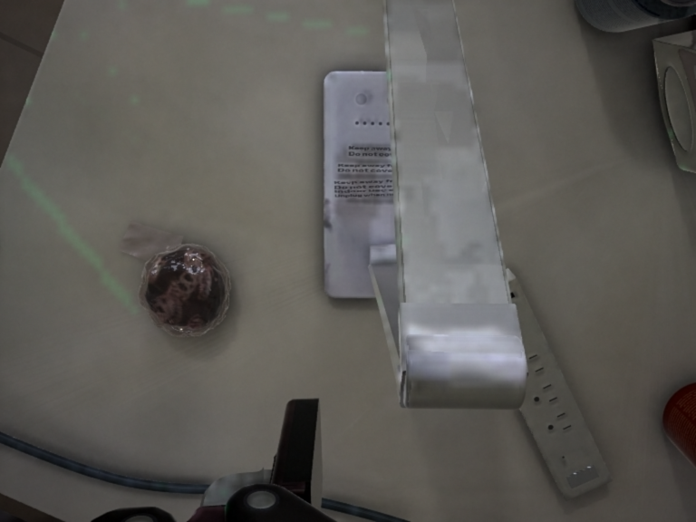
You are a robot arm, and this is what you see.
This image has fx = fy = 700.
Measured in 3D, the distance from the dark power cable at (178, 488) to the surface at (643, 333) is 426 mm.
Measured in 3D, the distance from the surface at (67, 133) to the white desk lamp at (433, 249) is 432 mm.
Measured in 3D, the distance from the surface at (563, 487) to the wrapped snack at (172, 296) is 363 mm.
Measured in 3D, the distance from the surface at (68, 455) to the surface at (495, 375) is 545 mm.
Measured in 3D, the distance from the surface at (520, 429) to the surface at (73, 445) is 397 mm.
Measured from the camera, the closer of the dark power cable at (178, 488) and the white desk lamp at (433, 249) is the white desk lamp.
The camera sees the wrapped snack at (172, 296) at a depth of 550 mm.
